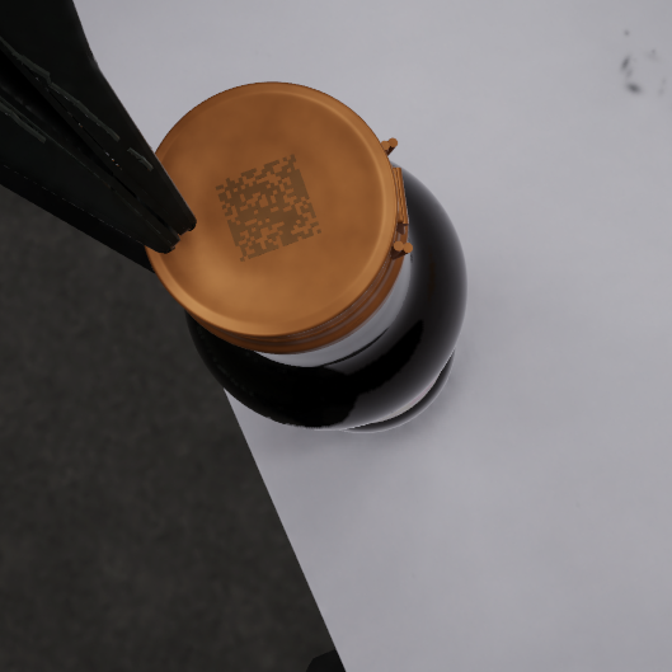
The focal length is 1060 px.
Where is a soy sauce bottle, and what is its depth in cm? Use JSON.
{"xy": [315, 338], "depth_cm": 17.1}
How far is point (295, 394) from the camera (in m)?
0.22
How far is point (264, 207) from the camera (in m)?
0.16
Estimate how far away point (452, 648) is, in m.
0.38
